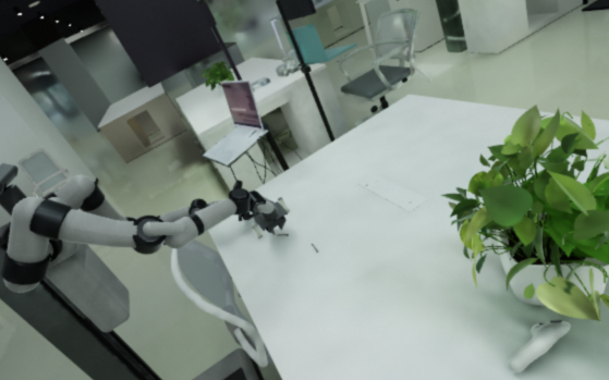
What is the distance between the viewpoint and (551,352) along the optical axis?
697 mm

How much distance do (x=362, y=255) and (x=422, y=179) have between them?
37.4 centimetres

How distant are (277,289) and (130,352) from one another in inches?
24.68

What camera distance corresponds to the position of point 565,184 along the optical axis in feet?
1.911

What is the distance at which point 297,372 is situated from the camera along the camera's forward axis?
0.860 m

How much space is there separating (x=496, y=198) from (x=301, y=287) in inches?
24.76

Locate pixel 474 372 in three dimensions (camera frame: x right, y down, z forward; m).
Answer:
(0.317, 0.342, 0.717)

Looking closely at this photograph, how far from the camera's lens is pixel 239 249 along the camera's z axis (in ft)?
4.522

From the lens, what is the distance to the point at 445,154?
136.3 cm

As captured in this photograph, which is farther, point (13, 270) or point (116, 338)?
point (116, 338)

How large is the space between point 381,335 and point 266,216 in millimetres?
540

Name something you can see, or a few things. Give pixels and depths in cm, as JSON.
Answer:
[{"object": "green plant", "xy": [574, 257], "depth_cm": 70.5}, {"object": "laptop", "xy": [244, 143], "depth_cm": 178.2}, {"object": "chair", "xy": [380, 75], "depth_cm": 288.9}]

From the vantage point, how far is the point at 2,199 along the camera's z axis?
0.961 meters

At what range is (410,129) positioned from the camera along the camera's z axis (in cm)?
162.5

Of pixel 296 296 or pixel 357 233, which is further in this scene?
pixel 357 233

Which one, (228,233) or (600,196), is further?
(228,233)

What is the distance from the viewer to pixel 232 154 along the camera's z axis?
5.746 ft

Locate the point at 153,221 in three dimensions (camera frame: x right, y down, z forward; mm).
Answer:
(-392, 82, 970)
